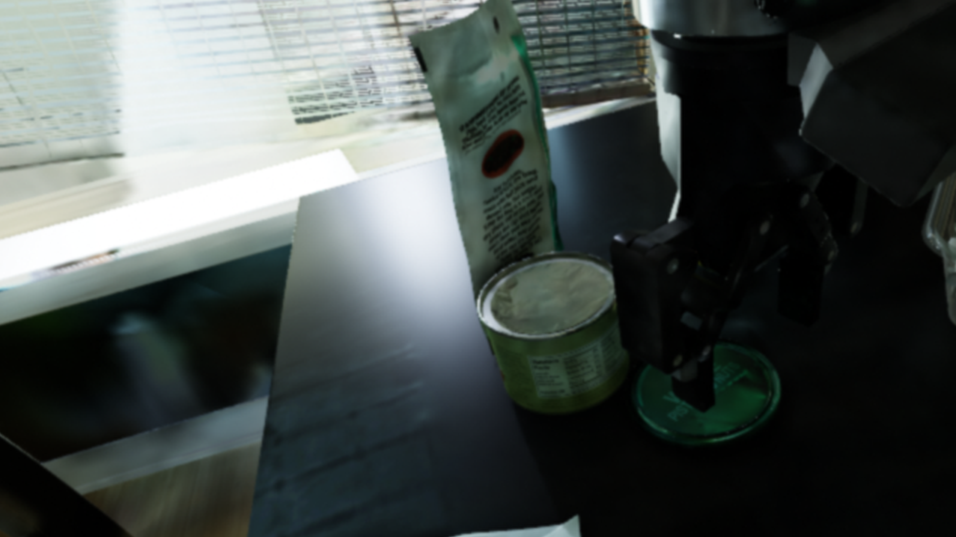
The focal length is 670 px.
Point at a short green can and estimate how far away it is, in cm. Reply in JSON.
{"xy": [565, 355], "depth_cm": 37.6}
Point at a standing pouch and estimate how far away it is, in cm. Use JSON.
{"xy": [491, 97], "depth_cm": 37.0}
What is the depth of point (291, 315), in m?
0.55
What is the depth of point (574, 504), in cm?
35.5
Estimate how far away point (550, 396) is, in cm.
39.7
